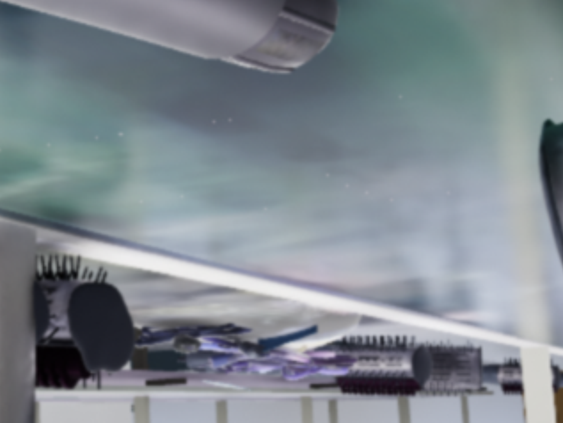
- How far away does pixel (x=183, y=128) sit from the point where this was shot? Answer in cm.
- Approximately 52.5 centimeters.
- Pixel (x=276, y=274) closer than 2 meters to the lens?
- Yes.
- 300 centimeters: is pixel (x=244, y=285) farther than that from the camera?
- No.
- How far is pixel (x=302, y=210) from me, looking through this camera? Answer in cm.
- Approximately 75.3 centimeters.
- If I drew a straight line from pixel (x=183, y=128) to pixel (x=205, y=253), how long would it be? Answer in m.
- Approximately 0.404 meters.
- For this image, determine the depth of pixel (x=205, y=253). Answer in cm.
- Approximately 92.4 centimeters.
